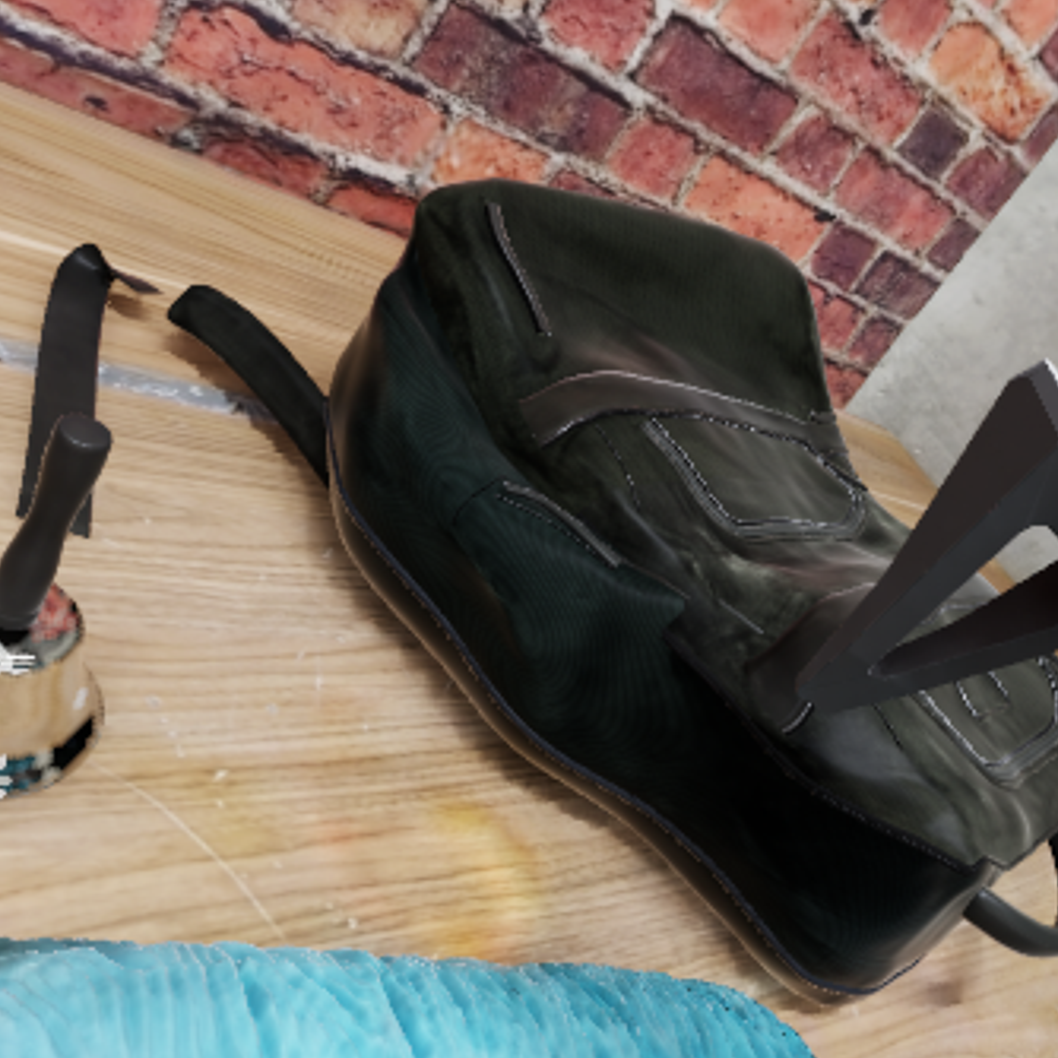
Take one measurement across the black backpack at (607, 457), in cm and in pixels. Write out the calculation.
Physical size ≈ 40.4 cm
Opposite edges: (417, 206), (960, 921)
Apparent size = √((960 − 417)² + (921 − 206)²) = 898 px
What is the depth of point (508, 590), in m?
0.39
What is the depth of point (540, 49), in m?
0.70
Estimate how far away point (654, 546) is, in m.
0.40
